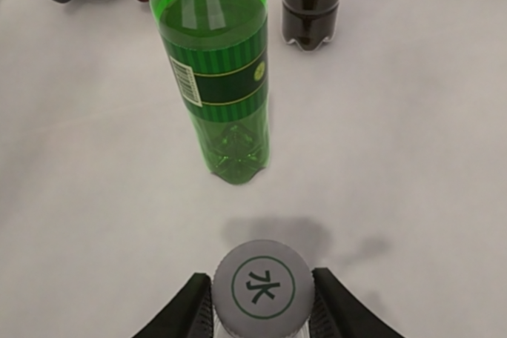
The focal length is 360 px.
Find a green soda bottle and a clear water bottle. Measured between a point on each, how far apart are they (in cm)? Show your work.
Green soda bottle: at (212, 32), depth ≈ 17.2 cm
Clear water bottle: at (268, 299), depth ≈ 10.3 cm
Gap across the image ≈ 11.3 cm
Depth gap = 17.2 − 10.3 = 6.9 cm
Total distance = √(gap across the image² + depth gap²) = √(11.3² + 6.9²) = 13.2 cm
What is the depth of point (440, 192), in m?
0.312
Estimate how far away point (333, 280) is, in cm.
10.5
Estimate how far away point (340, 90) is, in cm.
36.7
